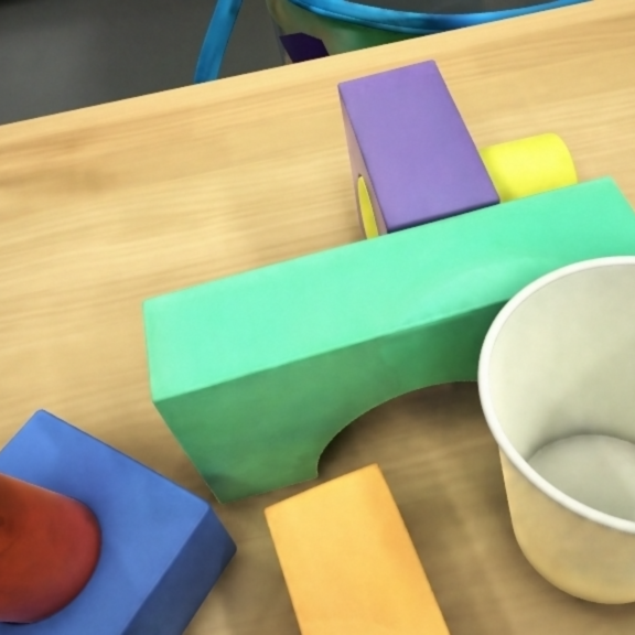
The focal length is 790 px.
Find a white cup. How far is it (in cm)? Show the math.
Location: (571, 391)
Endpoints: (626, 256), (626, 603)
Span in the image = 603 - 256 = 347 px
Physical span: about 10.1 cm
Depth = focal length * physical span / span in the image = 790 * 10.1 / 347 = 23.0 cm
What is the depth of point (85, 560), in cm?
22.8
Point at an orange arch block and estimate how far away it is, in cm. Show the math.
Location: (355, 516)
Endpoints: (291, 597), (414, 547)
Span in the image = sqrt((414 - 291)^2 + (597 - 547)^2) = 133 px
Physical span: about 3.7 cm
Depth = focal length * physical span / span in the image = 790 * 3.7 / 133 = 22.0 cm
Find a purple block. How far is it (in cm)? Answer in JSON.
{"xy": [413, 125], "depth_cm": 27.1}
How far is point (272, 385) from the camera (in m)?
0.228
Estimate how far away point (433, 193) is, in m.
0.252
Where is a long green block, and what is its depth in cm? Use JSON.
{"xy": [219, 373], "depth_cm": 22.2}
